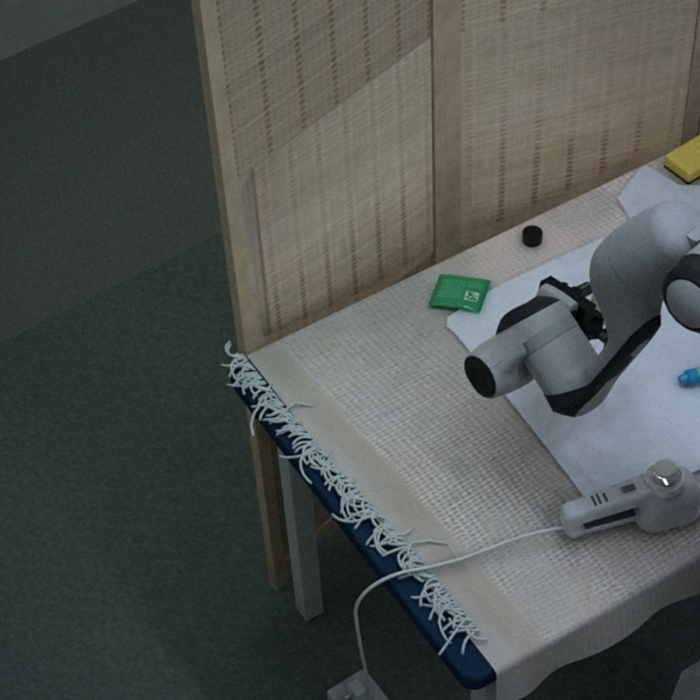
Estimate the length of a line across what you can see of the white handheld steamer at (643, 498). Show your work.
True span ≈ 21.2 cm
Endpoints: (562, 521), (697, 484)
Apparent span = √((697 − 562)² + (521 − 484)²) = 140 px
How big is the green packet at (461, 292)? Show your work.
True span ≈ 9.1 cm
Endpoints: (434, 289), (485, 296)
Apparent span = √((485 − 434)² + (296 − 289)²) = 51 px
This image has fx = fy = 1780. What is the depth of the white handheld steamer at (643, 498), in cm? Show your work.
Depth = focal length × true span / apparent span = 1780 × 21.2 / 140 = 269.5 cm
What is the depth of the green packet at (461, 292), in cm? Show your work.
Depth = focal length × true span / apparent span = 1780 × 9.1 / 51 = 317.6 cm
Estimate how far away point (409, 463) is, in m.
2.80
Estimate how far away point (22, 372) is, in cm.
392.5
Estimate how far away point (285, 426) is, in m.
2.84
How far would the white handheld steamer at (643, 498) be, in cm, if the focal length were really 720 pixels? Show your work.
Depth = focal length × true span / apparent span = 720 × 21.2 / 140 = 109.0 cm
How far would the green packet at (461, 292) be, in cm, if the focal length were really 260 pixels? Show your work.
Depth = focal length × true span / apparent span = 260 × 9.1 / 51 = 46.4 cm
